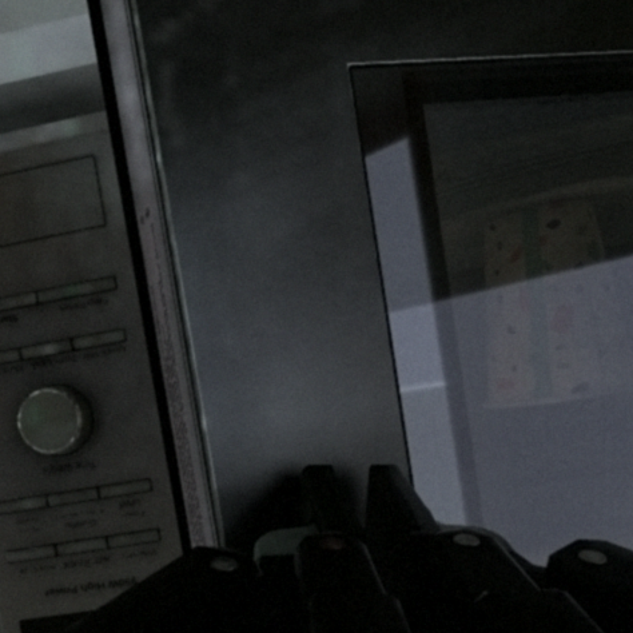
Prompt: From the camera's point of view, how much farther is point x=164, y=532 than point x=277, y=382? In cm, please. Leave out the unit.
Response: 13.0

Prompt: depth check: point x=485, y=584 beyond point x=206, y=226? Write 1 for yes and 0 for no.
Response: 0

Prompt: Camera-to-point x=299, y=289 range? In cm, please. Leave out the unit.
Response: 17.9

Prompt: Given point x=594, y=632 and point x=80, y=480, return the one farther from the camera.
Response: point x=80, y=480

Prompt: How far is point x=80, y=480 away from point x=164, y=532? In cm, please. Leave out the unit.
Response: 4.2

